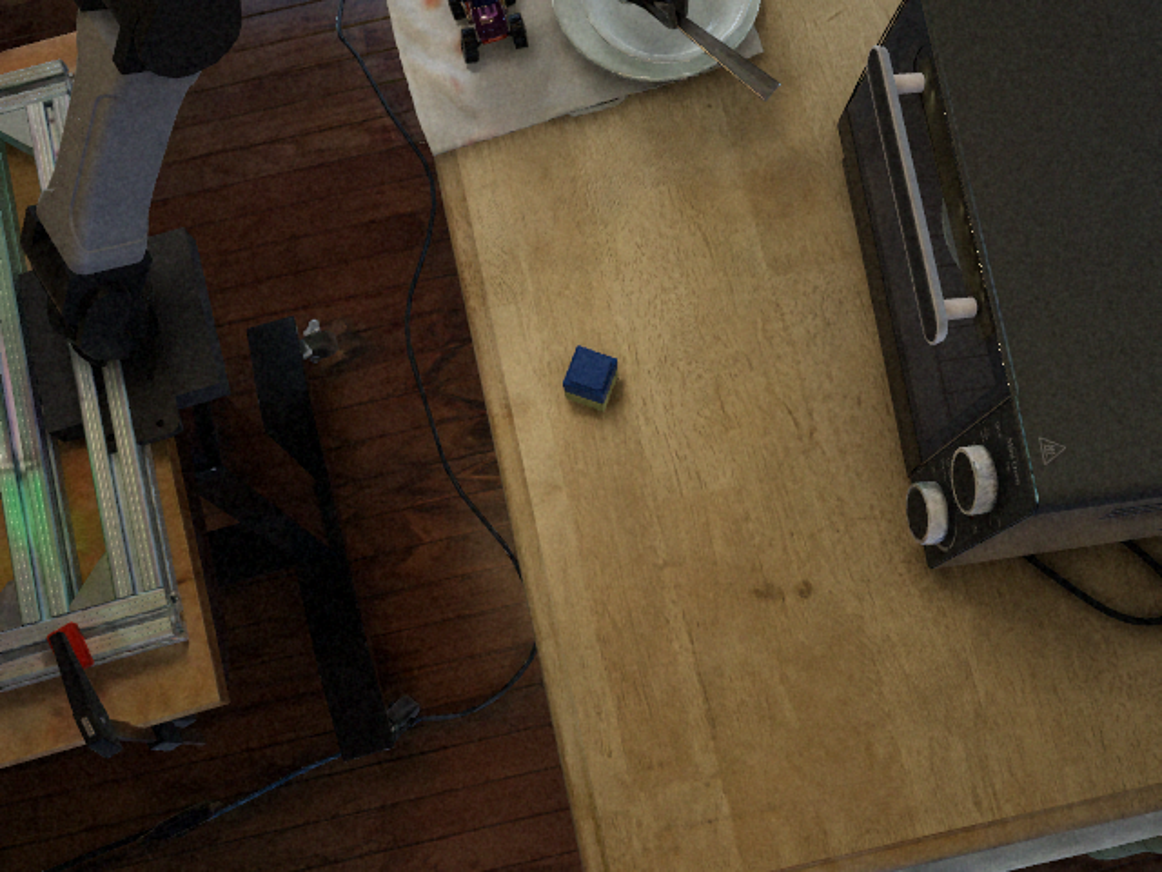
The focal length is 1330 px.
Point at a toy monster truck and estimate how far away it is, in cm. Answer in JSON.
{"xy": [498, 28], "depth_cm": 106.1}
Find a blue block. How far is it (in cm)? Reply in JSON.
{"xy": [583, 375], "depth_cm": 98.1}
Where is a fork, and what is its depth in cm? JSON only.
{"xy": [710, 42], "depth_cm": 102.2}
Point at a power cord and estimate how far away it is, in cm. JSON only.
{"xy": [1142, 620], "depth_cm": 95.0}
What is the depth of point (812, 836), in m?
0.93
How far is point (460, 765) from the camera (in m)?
1.84
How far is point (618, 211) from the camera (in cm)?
105.9
